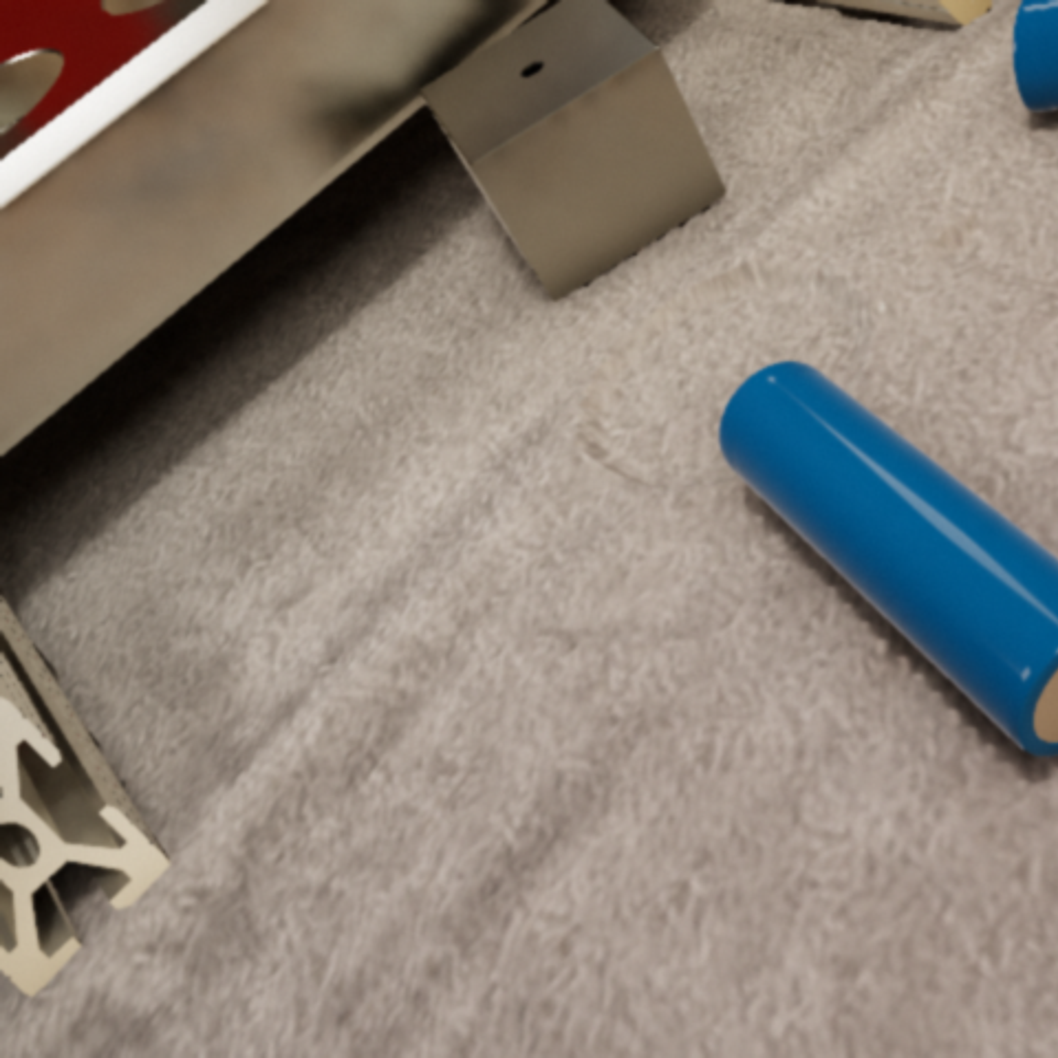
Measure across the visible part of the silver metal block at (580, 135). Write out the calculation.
True size ≈ 4.8 cm
Edge pixels: (514, 30), (647, 243)
Size in pixels = √((647 − 514)² + (243 − 30)²) = 251 px
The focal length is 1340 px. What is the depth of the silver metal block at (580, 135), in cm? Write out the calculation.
Depth = focal length × true size ÷ size in pixels = 1340 × 4.8 ÷ 251 = 25.6 cm
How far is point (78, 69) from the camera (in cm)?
23.5
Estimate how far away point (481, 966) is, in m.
0.162
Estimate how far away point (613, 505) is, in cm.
20.4
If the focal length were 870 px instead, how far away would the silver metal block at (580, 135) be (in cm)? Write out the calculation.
Depth = focal length × true size ÷ size in pixels = 870 × 4.8 ÷ 251 = 16.6 cm
